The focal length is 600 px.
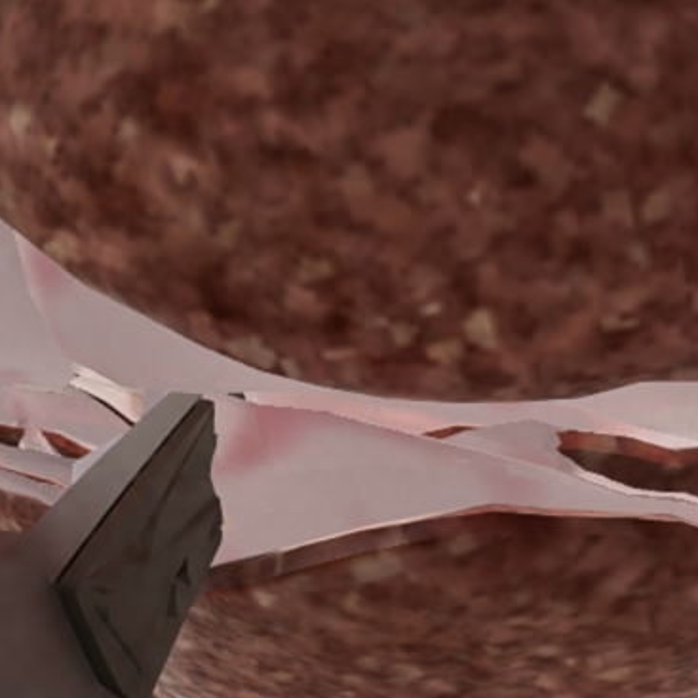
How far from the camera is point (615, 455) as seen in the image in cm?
6.3

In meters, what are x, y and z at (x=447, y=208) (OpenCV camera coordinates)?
(0.008, -0.011, 0.047)

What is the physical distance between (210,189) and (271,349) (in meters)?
0.02

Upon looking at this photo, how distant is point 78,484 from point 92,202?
26 millimetres

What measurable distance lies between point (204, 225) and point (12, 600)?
0.03m

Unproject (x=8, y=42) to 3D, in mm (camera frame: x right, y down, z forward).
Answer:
(-32, -28, 45)

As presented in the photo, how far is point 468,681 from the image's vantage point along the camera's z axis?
6.9 centimetres

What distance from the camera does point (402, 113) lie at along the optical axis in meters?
0.04

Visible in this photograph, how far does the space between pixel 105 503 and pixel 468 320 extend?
0.04 metres

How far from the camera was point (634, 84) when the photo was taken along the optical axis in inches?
1.54

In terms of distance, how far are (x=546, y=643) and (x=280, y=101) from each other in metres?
0.06

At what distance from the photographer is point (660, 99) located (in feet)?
0.13

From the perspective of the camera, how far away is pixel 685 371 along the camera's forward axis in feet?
0.17

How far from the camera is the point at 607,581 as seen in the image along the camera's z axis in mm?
57

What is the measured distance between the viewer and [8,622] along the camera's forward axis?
3.5cm

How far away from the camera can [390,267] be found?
5.0 centimetres

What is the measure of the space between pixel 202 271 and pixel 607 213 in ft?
0.12

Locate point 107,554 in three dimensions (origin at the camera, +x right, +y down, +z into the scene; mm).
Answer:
(-20, 16, 45)
